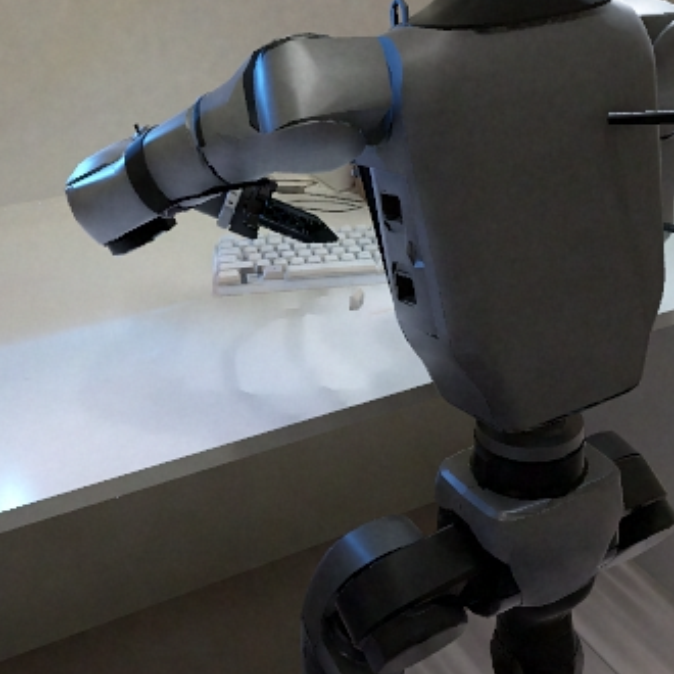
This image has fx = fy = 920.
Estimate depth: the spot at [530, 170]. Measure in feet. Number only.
1.9
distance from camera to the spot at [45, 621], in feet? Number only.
5.3
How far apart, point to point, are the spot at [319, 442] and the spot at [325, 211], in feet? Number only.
2.0
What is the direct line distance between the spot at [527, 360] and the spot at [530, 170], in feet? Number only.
0.4
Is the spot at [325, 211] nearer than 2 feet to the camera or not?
nope
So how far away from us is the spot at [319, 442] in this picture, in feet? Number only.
5.7
